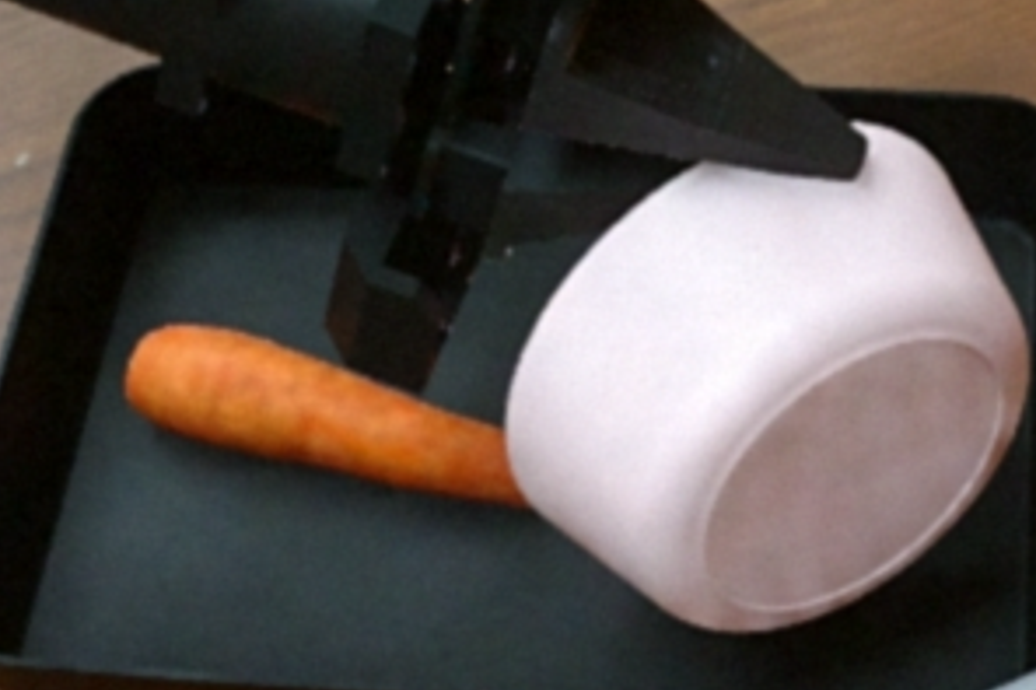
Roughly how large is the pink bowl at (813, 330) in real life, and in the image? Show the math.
Real span ≈ 10.9 cm
Edge pixels: (598, 560), (958, 199)
Span in the image = √((958 − 598)² + (560 − 199)²) = 510 px
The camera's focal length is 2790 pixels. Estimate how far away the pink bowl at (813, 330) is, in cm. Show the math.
Distance from the camera = focal length × real span ÷ span in the image = 2790 × 10.9 ÷ 510 = 59.6 cm
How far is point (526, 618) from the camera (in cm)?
68.7
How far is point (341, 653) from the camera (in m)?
0.684
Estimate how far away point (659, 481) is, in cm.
57.2
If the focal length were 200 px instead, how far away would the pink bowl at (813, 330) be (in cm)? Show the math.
Distance from the camera = focal length × real span ÷ span in the image = 200 × 10.9 ÷ 510 = 4.3 cm
